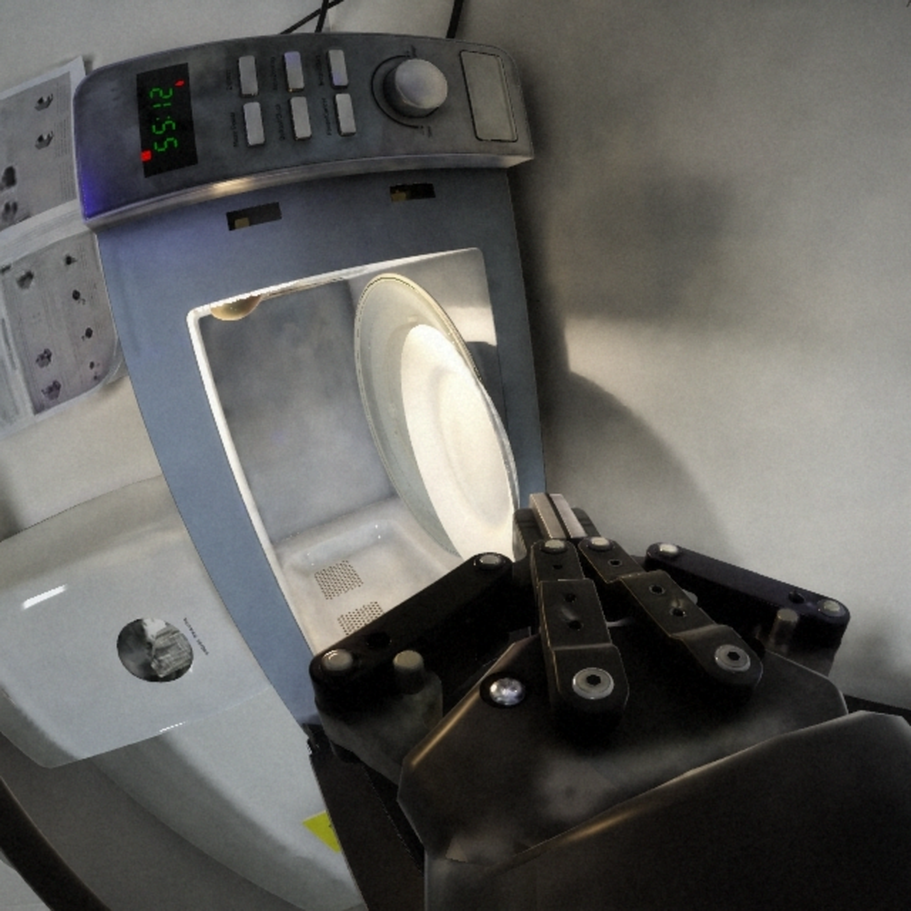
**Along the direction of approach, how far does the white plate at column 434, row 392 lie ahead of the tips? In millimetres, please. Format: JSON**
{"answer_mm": 204}

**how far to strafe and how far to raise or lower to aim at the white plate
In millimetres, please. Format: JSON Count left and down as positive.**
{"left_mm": 44, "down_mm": -13}

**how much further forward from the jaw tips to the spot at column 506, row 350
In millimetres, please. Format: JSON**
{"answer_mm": 144}

